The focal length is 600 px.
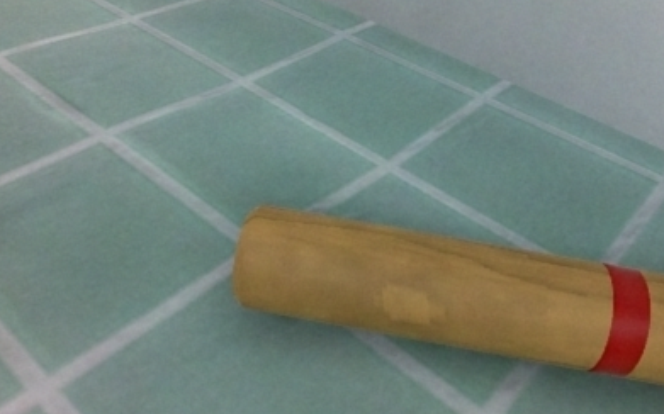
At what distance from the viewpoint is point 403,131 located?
13.9 cm

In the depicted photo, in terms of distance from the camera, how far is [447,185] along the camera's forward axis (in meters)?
0.125

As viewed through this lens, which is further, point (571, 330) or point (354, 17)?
point (354, 17)

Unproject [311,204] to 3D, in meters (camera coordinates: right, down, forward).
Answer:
(-0.004, 0.000, 0.115)

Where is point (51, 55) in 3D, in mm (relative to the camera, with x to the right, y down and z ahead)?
(-70, -38, 151)

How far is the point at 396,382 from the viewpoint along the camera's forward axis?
0.086 metres

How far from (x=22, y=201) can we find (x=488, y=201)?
0.089 m

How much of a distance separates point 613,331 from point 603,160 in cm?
6.6

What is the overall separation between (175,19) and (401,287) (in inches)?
4.99

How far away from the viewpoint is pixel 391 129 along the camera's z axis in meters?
0.139

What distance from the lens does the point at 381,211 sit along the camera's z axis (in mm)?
116

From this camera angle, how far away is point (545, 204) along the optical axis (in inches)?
4.81

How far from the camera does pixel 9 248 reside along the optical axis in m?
0.100

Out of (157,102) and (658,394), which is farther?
(157,102)

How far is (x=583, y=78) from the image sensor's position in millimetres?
148

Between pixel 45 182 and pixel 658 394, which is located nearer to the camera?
pixel 658 394

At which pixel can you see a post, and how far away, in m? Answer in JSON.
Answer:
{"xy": [270, 270], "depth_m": 0.082}

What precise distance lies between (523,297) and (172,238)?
0.195ft
